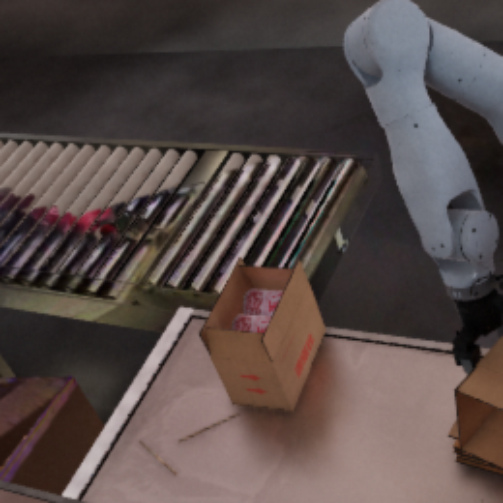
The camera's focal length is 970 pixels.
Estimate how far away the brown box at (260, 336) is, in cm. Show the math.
Real size ~ 28.7 cm
Endpoints: (233, 403), (289, 267)
Apparent size = sqrt((289 - 233)**2 + (403 - 267)**2) = 147 px
Distance from the camera = focal length * real size / apparent size = 970 * 28.7 / 147 = 189.4 cm
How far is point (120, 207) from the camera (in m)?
2.746
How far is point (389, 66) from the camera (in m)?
1.404
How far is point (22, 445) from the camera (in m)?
2.432
